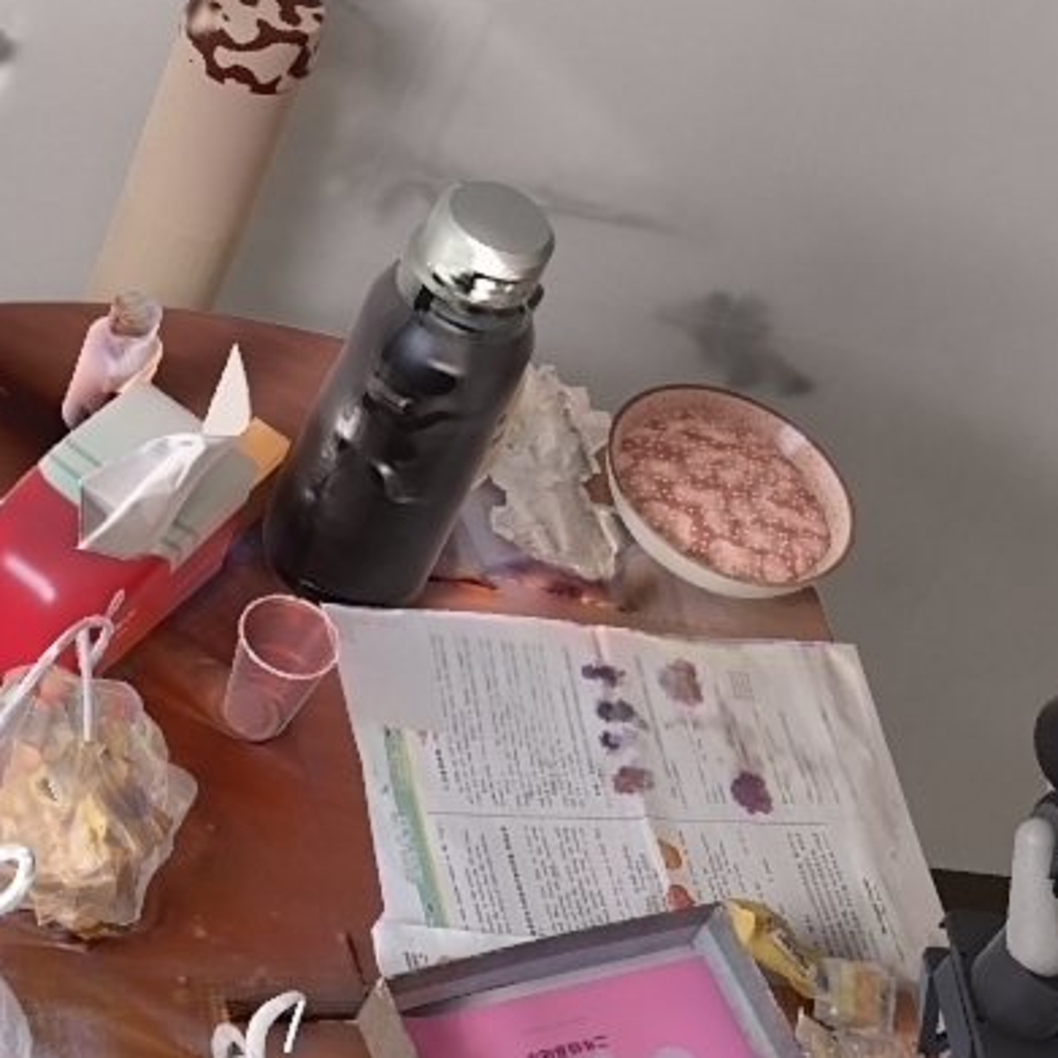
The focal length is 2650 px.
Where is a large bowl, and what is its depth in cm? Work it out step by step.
Position in the image: (691, 477)
Endpoints: (632, 397), (815, 581)
Span in pixels = √((815 - 632)² + (581 - 397)²) = 260 px
Physical span ≈ 17.8 cm
Distance = focal length × physical span / span in pixels = 2650 × 17.8 / 260 = 181.4 cm
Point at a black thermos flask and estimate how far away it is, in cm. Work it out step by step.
Position in the image: (385, 418)
Endpoints: (311, 410), (473, 484)
Span in pixels = √((473 - 311)² + (484 - 410)²) = 178 px
Physical span ≈ 10.8 cm
Distance = focal length × physical span / span in pixels = 2650 × 10.8 / 178 = 160.8 cm
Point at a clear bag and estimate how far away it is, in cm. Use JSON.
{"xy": [74, 775], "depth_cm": 139.6}
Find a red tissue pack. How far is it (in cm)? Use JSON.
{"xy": [79, 523], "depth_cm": 149.0}
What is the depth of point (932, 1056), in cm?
151.6
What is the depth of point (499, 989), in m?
1.49
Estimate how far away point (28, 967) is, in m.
1.40
